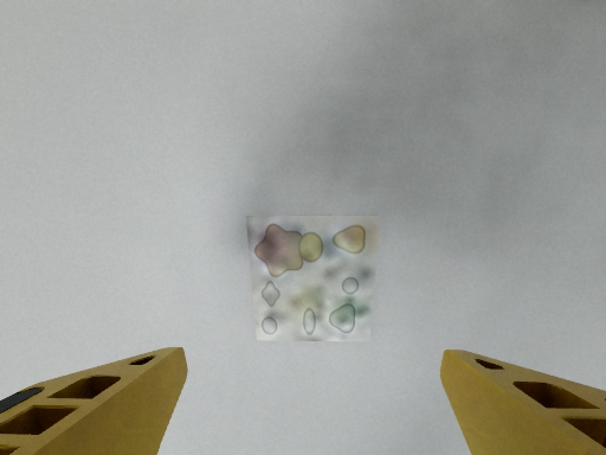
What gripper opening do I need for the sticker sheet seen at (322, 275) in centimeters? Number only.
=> 6.9
